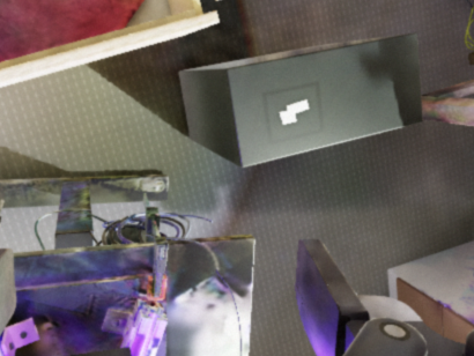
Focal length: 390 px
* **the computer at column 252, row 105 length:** 0.660 meters
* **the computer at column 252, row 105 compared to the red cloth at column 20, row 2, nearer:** the red cloth
